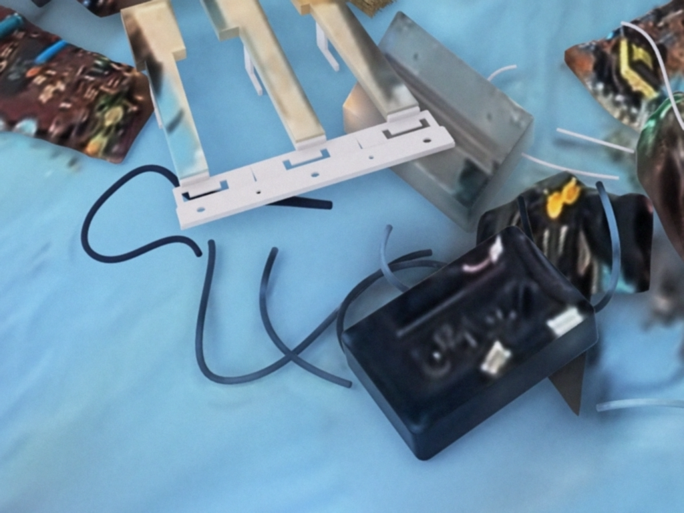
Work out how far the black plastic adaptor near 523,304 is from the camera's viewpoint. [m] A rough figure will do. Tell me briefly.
Somewhere near 1.3 m.
